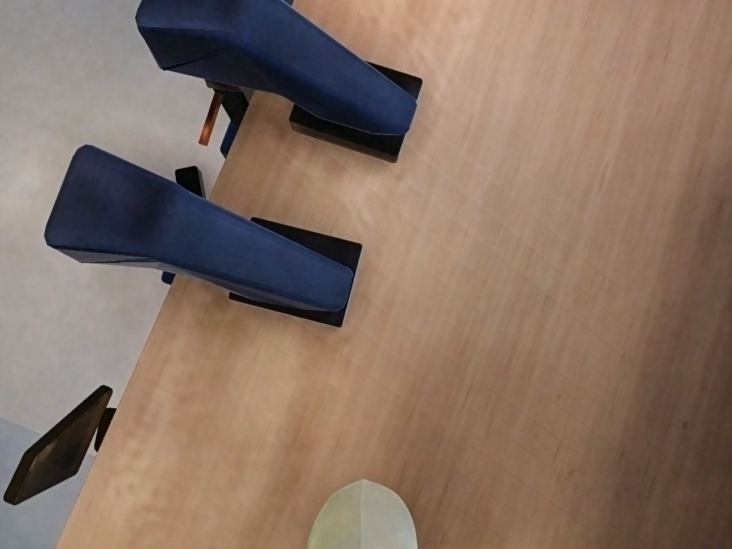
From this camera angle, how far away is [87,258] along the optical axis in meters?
0.152

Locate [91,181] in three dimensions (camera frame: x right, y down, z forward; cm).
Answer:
(-6.2, -2.1, 14.0)

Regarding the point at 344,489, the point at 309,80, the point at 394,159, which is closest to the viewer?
the point at 344,489

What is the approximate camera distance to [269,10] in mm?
146

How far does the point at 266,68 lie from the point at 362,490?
10.0 centimetres

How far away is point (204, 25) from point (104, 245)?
56 mm

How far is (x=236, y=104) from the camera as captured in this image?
0.207m

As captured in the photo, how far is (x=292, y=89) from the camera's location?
0.521 ft

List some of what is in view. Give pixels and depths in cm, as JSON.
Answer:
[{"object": "blue clamp", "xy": [288, 50], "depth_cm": 15.0}]

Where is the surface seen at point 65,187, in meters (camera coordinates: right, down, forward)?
(-0.068, -0.020, 0.141)

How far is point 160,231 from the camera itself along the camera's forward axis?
13.7 cm

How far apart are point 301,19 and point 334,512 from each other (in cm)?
11.2

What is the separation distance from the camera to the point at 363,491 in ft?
0.410

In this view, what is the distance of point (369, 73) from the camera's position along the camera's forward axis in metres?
0.161

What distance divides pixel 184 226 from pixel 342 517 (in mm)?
71

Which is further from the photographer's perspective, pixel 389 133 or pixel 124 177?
pixel 389 133

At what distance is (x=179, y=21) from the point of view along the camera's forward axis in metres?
0.146

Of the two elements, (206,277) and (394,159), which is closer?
(206,277)
